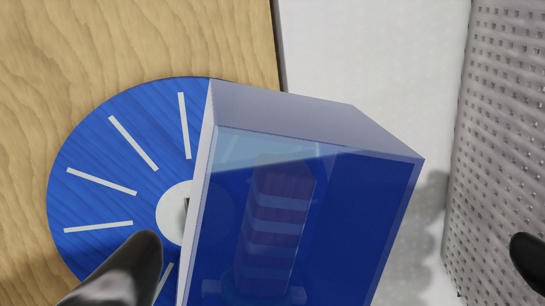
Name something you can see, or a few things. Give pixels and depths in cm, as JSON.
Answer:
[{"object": "translucent blue container", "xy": [270, 175], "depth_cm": 9.9}]

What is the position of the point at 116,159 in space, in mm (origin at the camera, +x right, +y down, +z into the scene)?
(-58, 2, 149)

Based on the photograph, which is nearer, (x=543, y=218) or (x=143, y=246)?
(x=143, y=246)

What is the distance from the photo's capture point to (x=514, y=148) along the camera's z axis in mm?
133

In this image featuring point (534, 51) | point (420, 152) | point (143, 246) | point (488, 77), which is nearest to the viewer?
point (143, 246)

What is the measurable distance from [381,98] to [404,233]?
69 mm

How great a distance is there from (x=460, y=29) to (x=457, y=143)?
0.05 metres

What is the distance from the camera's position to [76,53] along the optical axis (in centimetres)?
13.7

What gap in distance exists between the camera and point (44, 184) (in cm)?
15.2

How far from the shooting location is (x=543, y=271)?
8.3cm

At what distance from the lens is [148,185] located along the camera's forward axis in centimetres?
15.5

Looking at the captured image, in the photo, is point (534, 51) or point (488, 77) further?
point (488, 77)

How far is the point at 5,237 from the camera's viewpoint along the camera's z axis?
6.19 inches

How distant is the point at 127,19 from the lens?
13.6cm

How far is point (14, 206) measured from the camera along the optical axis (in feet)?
0.50

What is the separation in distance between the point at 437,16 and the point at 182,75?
9.9cm

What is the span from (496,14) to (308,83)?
0.225 feet

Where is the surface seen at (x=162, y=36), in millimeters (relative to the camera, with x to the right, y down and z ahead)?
(-38, -41, 139)
